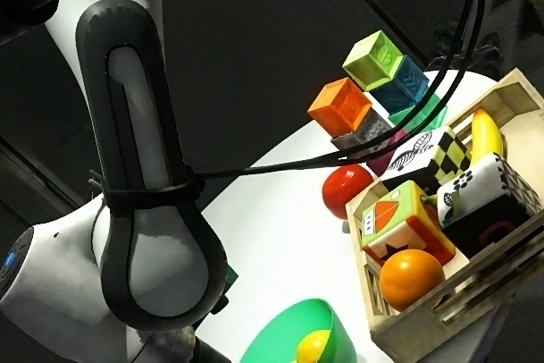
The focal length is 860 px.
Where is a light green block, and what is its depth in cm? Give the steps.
Pixel: (372, 54)
Edges: (353, 80), (393, 43)
Span in pixels = √((393 − 353)² + (80 − 43)²) = 54 px
Physical span ≈ 7.5 cm
Distance from the camera = focal length × physical span ÷ span in pixels = 860 × 7.5 ÷ 54 = 119.4 cm
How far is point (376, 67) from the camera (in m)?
1.20
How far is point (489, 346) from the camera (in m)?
0.85
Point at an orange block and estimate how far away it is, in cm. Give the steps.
Pixel: (338, 113)
Edges: (321, 126), (359, 89)
Span in pixels = √((359 − 321)² + (126 − 89)²) = 53 px
Physical span ≈ 7.4 cm
Distance from the camera = focal length × physical span ÷ span in pixels = 860 × 7.4 ÷ 53 = 120.1 cm
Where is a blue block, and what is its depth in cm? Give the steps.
Pixel: (399, 97)
Edges: (383, 107), (420, 69)
Span in pixels = √((420 − 383)² + (107 − 69)²) = 53 px
Physical span ≈ 7.5 cm
Distance from the camera = focal length × physical span ÷ span in pixels = 860 × 7.5 ÷ 53 = 121.7 cm
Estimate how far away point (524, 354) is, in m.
1.89
